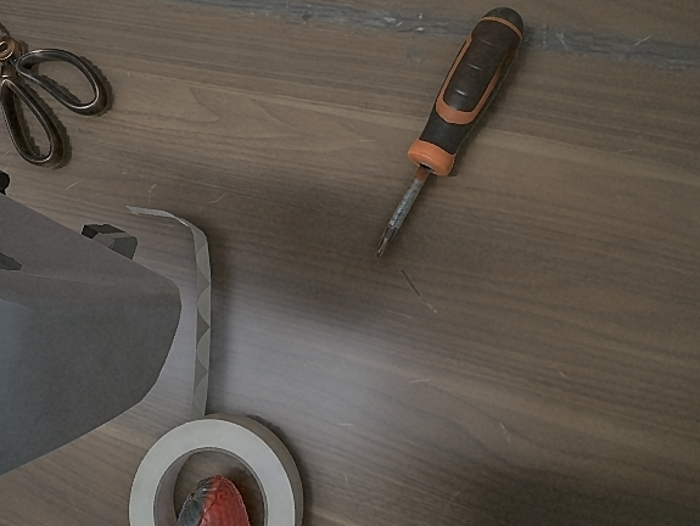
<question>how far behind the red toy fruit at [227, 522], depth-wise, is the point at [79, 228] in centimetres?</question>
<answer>Something like 7.6 cm.</answer>
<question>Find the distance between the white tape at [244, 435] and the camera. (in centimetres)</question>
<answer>About 34.6 cm.</answer>
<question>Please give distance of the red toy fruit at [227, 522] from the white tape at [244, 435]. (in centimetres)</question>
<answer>Somewhere around 5.3 cm.</answer>
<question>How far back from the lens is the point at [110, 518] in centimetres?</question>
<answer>It's roughly 37.8 cm from the lens.</answer>
